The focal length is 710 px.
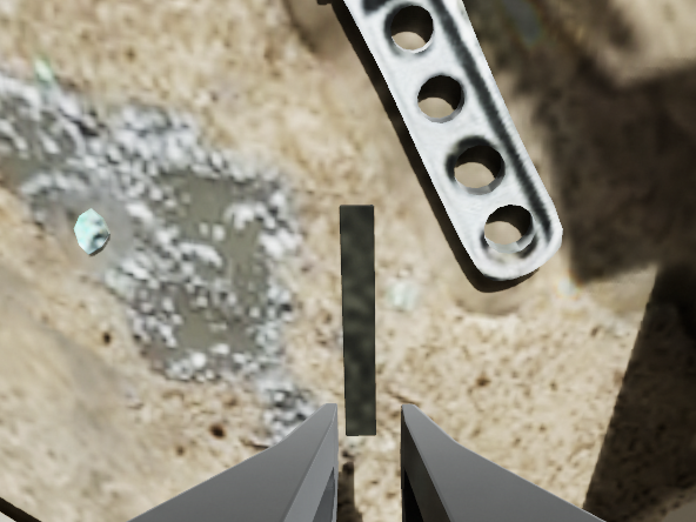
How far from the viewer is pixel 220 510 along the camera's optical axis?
8.4 cm

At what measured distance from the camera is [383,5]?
0.191 meters

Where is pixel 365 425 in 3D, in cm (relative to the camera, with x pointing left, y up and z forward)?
(-0.6, -5.8, 24.8)

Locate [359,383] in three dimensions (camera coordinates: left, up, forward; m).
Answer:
(-0.004, -0.042, 0.242)

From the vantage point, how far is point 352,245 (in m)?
0.223

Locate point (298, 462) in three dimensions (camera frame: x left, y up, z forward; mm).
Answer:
(7, -29, 103)

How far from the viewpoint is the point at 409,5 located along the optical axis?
191 mm

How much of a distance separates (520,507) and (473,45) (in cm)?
14.1

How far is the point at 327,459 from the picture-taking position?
0.404ft

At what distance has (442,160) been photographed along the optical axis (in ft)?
0.678

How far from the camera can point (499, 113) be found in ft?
0.657

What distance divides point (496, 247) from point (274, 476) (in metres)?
0.139

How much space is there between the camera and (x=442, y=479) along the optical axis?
9.5 centimetres

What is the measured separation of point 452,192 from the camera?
0.689ft
